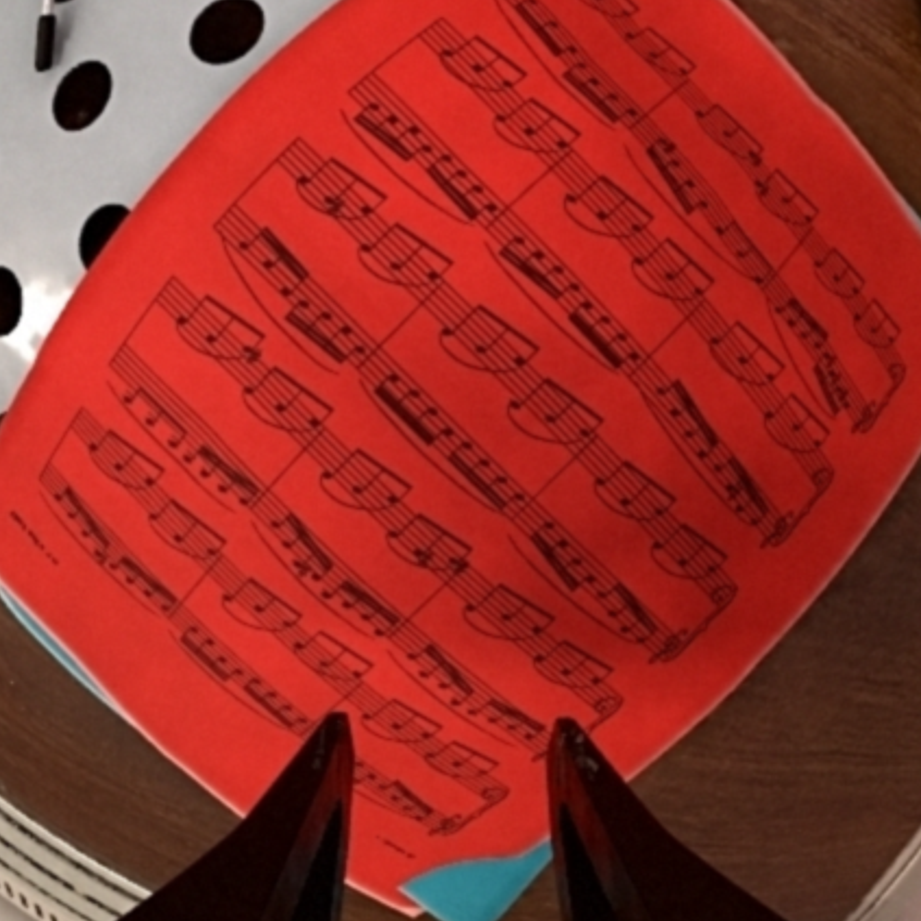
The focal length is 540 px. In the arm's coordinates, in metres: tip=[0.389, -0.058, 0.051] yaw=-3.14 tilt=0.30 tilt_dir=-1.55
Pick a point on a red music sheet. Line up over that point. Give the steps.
Red music sheet: pixel (565, 347)
Going straight down, the gripper lands at: (451, 631)
Gap right in the picture ~ 0.024 m
Gap up in the picture ~ 0.073 m
Picture right, in the arm's axes = (cos(yaw), sin(yaw)) = (cos(-3.14), sin(-3.14)) = (-1.000, -0.002)
Picture up, in the arm's axes = (-sin(yaw), cos(yaw)) = (0.002, -1.000)
Move = gap right * picture right + gap up * picture up = 0.024 * (-1.000, -0.002) + 0.073 * (0.002, -1.000) = (-0.024, -0.073) m
New position = tip + move = (0.389, -0.058) + (-0.024, -0.073) = (0.365, -0.131) m
Length of the move = sqrt((-0.024)**2 + (-0.073)**2) = 0.077 m
Already lined up (within 0.02 m)? 0.077 >= 0.02, so no
